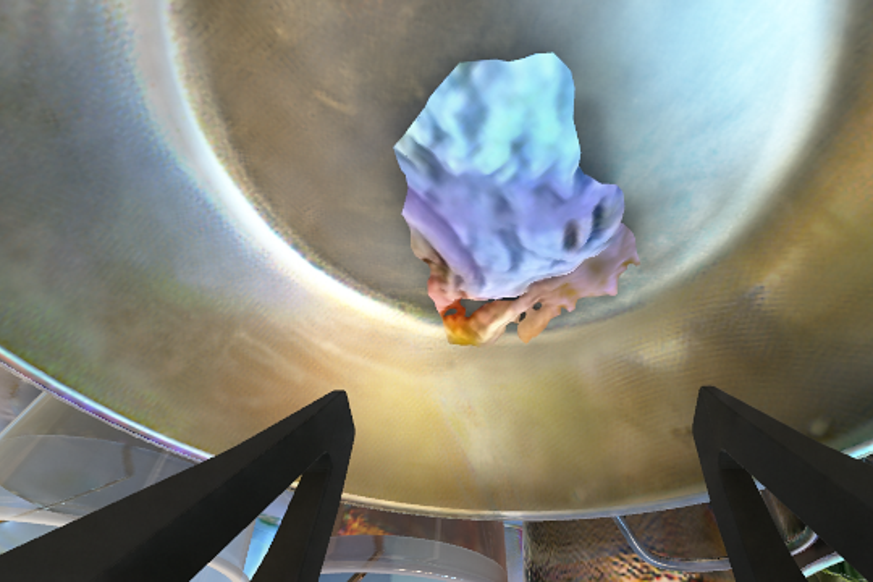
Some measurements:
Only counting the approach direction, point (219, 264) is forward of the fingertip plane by 9 centimeters.
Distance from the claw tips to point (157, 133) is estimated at 16 centimeters.
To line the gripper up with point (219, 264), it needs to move 12 centimeters left.
